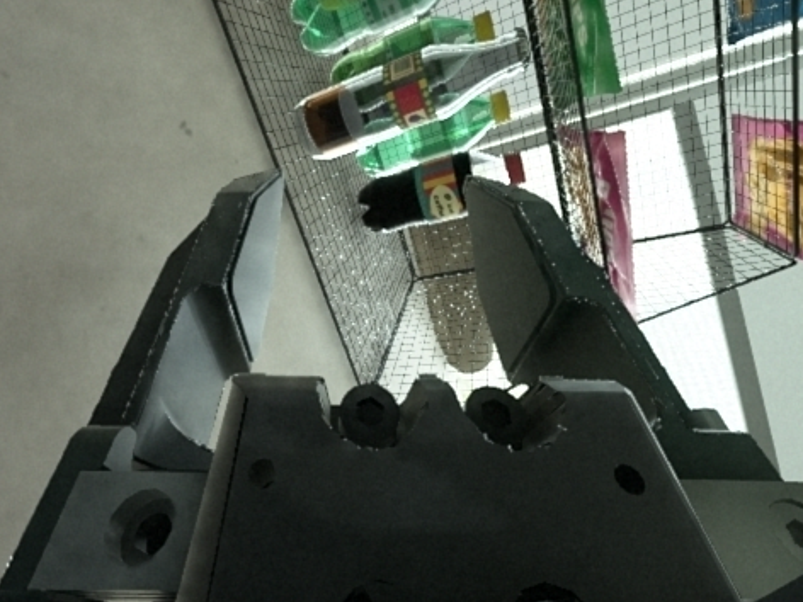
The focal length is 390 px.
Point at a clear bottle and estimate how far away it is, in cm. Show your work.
Location: (407, 96)
Edge pixels: (297, 137), (520, 48)
Size in the image = √((520 - 297)² + (137 - 48)²) = 240 px
Real size ≈ 17.2 cm
Distance from the camera = focal length · real size / size in the image = 390 · 17.2 / 240 = 27.9 cm
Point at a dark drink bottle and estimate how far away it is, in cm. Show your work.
Location: (436, 201)
Edge pixels: (425, 161), (440, 222)
Size in the image = √((440 - 425)² + (222 - 161)²) = 63 px
Real size ≈ 6.2 cm
Distance from the camera = focal length · real size / size in the image = 390 · 6.2 / 63 = 38.4 cm
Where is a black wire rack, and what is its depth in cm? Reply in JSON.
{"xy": [734, 227], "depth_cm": 41.0}
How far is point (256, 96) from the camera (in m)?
0.287
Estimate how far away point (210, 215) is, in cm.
7.4
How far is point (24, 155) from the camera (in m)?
0.136
